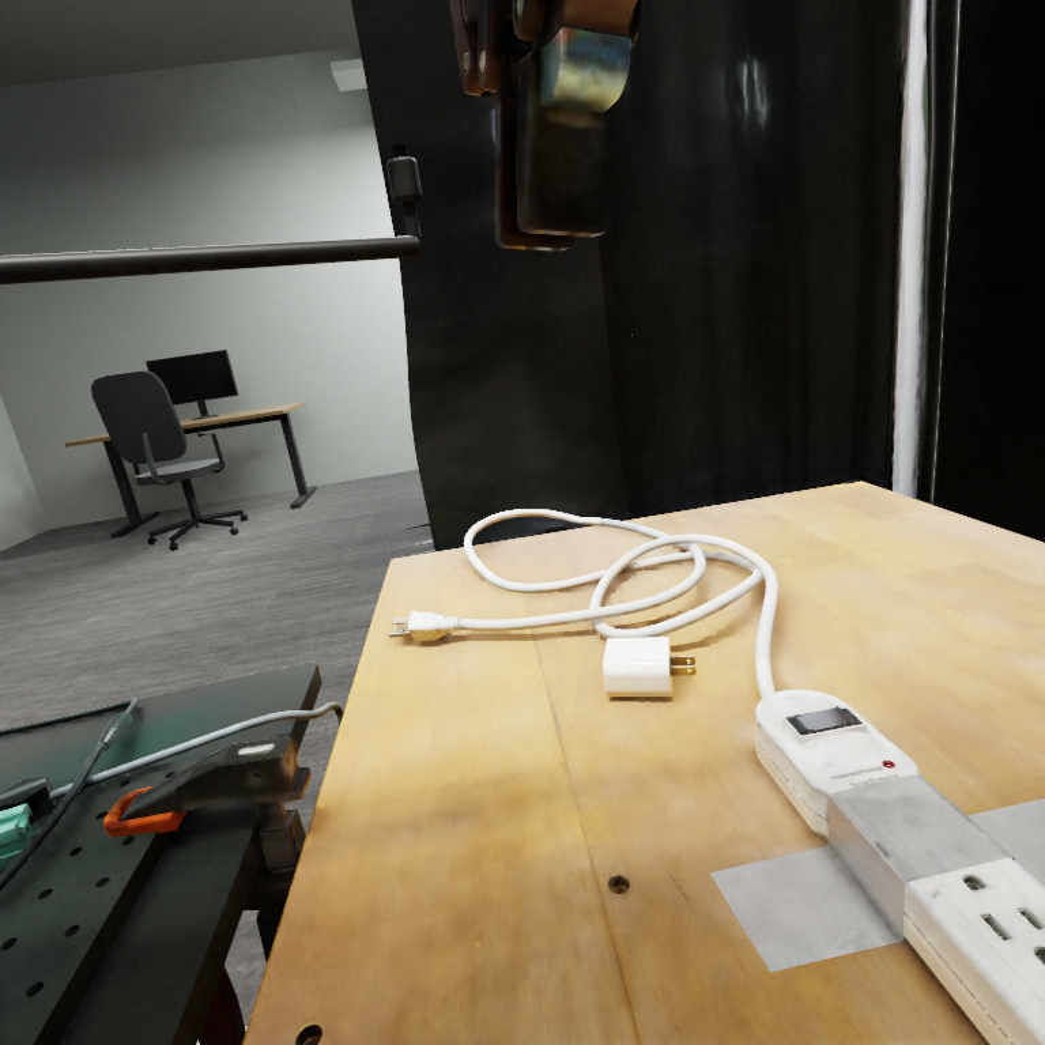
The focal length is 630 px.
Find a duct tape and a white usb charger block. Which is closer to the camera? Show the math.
Duct tape: at (780, 913), depth ≈ 25.2 cm
White usb charger block: at (641, 676), depth ≈ 39.9 cm
Comparison: 25.2 < 39.9
Answer: duct tape
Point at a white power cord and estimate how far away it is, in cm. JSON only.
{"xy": [759, 568], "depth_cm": 52.7}
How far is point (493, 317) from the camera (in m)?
0.89
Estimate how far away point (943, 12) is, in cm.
62.3
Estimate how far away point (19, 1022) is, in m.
0.23
